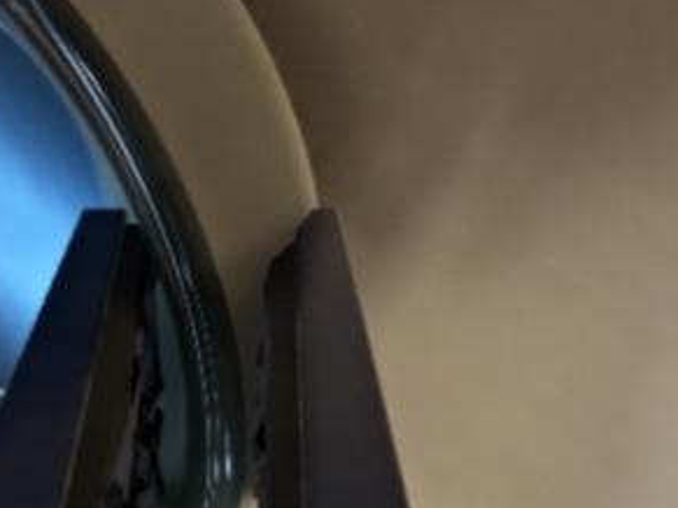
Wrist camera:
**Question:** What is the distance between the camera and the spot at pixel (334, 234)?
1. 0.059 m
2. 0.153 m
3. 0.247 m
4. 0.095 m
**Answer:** 2

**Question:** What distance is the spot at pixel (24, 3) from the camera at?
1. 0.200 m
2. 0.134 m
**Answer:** 2

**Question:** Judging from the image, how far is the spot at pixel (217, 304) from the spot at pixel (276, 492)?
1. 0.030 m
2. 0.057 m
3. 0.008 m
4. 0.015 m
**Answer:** 1

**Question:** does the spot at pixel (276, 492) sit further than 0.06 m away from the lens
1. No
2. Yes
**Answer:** 2

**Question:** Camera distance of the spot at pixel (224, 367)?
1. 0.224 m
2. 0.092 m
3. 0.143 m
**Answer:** 3

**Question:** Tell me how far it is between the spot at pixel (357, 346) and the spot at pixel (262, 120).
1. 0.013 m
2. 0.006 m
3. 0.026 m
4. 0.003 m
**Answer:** 3

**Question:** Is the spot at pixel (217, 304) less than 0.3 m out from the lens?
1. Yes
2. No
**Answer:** 1

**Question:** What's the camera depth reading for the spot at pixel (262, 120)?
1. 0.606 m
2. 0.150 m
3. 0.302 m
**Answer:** 2

